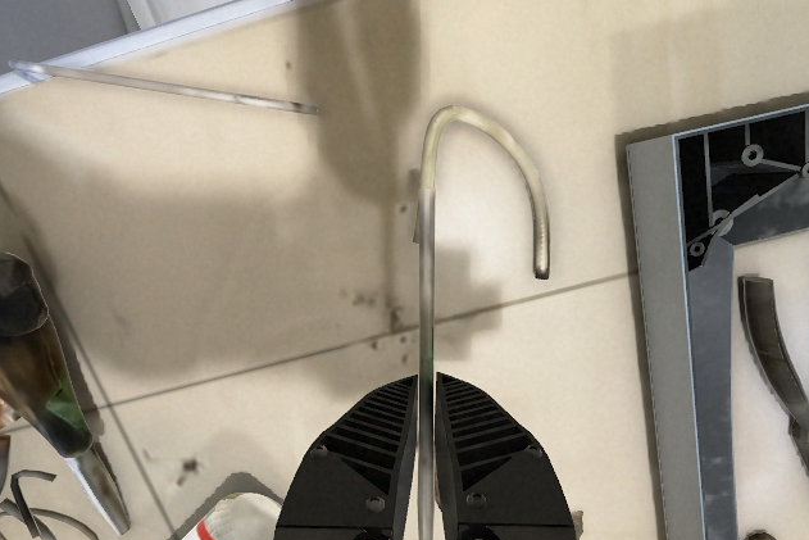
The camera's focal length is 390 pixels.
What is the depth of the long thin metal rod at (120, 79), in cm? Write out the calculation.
Actual size ≈ 13.8 cm
Opposite edges: (9, 63), (319, 110)
Size in the image = √((319 - 9)² + (110 - 63)²) = 314 px
Depth = focal length × actual size / size in the image = 390 × 13.8 / 314 = 17.1 cm
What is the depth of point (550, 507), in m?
0.08
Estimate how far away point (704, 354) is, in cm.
20.2
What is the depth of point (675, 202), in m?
0.15
